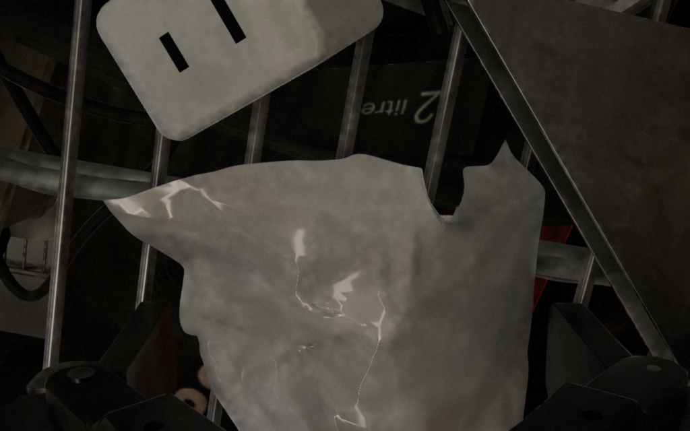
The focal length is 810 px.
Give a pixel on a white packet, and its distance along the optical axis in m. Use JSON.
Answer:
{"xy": [331, 333], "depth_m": 0.155}

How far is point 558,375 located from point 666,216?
0.162 ft

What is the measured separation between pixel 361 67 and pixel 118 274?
39.2 cm

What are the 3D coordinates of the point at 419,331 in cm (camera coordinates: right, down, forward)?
(1.4, 2.2, 15.4)

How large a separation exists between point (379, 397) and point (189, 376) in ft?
1.37

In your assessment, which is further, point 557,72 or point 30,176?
point 30,176

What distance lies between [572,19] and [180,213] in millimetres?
78

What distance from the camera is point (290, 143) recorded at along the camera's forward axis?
0.885ft

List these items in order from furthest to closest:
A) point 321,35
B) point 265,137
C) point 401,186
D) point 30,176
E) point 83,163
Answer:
point 265,137 > point 83,163 > point 30,176 > point 401,186 > point 321,35

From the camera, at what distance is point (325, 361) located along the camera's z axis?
15.8cm

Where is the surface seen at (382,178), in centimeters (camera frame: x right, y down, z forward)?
(0.7, -0.7, 15.6)

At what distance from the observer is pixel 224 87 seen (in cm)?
14.0

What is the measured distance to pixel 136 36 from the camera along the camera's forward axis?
14.3cm

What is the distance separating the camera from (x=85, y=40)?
174mm

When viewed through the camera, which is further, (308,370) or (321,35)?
(308,370)

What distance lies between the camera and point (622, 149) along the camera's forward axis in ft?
0.46

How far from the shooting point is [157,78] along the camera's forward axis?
14.5 centimetres

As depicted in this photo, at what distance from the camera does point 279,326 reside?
15.8 cm
